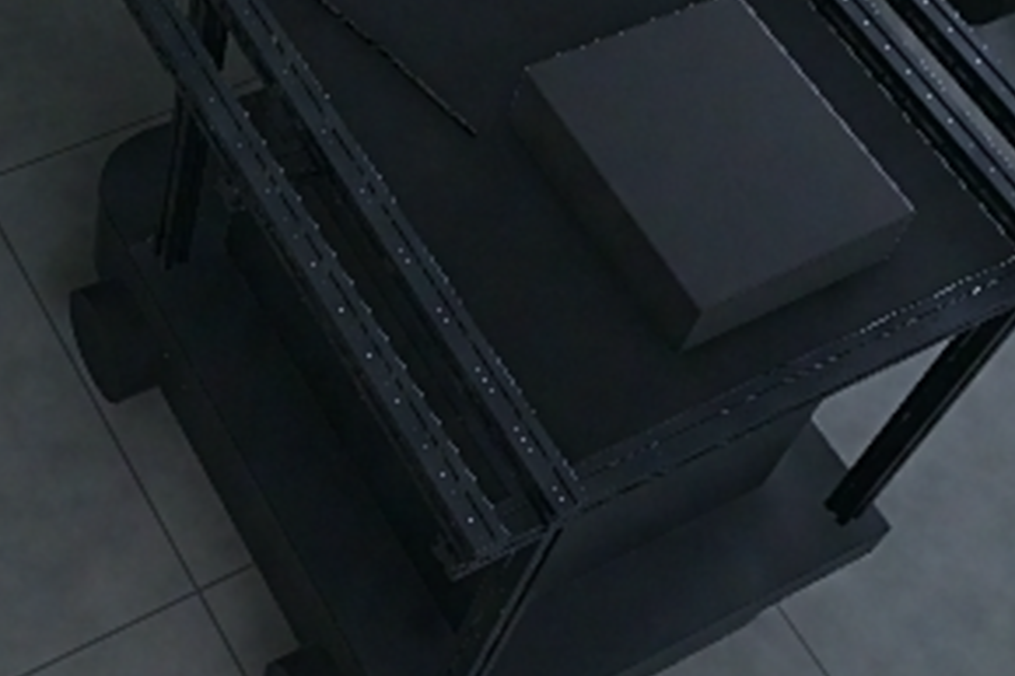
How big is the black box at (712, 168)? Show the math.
Physical size ~ 26.9 cm
Edge pixels: (618, 35), (804, 297)
Size in pixels = sqrt((804 - 618)**2 + (297 - 35)**2) = 321 px
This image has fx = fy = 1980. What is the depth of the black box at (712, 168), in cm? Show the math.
Depth = focal length * physical size / size in pixels = 1980 * 26.9 / 321 = 165.9 cm
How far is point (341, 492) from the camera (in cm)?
202.5
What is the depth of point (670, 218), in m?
1.60
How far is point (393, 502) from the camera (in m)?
1.98
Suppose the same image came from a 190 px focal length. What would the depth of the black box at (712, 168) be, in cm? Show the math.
Depth = focal length * physical size / size in pixels = 190 * 26.9 / 321 = 15.9 cm
